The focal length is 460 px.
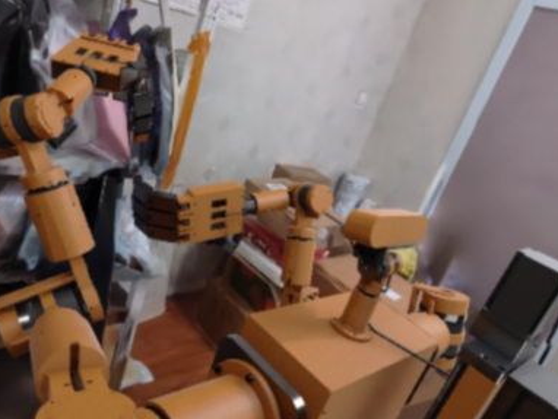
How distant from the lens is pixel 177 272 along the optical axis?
246.2 cm

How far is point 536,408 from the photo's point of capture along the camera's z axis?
499mm

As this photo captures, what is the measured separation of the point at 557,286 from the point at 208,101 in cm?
180.7

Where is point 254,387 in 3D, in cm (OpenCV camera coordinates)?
(-3.0, 22.2, 56.5)

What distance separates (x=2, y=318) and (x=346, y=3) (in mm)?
2298

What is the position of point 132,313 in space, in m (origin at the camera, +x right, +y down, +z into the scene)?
(-0.523, 0.369, 1.600)

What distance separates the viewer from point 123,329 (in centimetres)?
162.3

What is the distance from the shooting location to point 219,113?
2.183 meters

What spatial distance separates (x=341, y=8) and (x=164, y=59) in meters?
1.478

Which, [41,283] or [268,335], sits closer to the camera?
[268,335]

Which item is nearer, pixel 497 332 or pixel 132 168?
pixel 497 332

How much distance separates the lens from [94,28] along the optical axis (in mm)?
1323

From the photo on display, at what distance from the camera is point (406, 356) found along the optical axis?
0.683 meters

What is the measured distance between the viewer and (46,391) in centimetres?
49.4

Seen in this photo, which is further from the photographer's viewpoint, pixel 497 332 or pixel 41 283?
pixel 41 283

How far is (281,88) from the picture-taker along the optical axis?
2392 millimetres

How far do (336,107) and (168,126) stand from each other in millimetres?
1643
